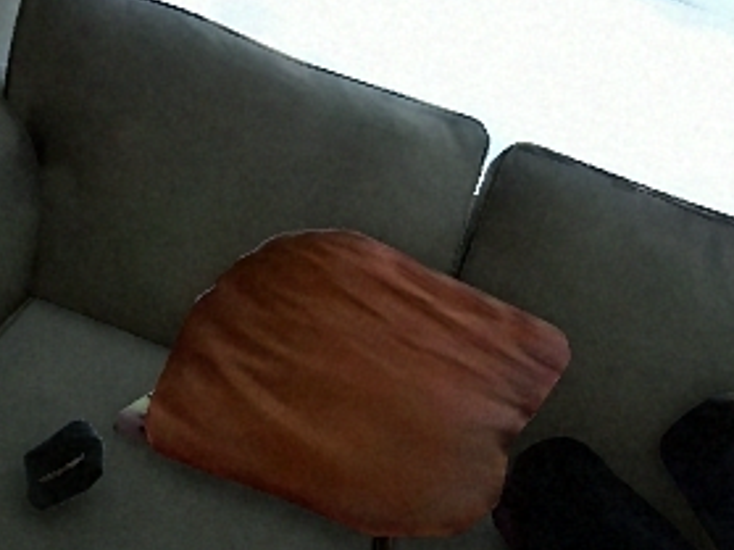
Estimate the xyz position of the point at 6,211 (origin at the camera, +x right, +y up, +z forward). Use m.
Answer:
(-0.463, 0.081, 1.217)

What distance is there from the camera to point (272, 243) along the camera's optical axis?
3.987 ft

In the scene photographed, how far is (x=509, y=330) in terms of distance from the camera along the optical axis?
1220mm

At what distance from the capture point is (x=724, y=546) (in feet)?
4.044

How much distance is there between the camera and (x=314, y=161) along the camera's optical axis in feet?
4.401

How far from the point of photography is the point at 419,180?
4.467 ft

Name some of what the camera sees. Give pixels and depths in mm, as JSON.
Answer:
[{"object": "orange pillow", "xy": [388, 338], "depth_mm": 1168}, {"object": "black case", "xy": [56, 477], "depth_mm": 947}]

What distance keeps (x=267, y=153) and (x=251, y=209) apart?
82 mm

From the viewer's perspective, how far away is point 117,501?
1016mm

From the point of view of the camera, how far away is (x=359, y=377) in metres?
1.134

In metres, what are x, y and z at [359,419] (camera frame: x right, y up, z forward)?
(-0.010, -0.165, 1.112)

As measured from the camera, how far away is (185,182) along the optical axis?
1.322 m

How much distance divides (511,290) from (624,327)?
0.160 meters
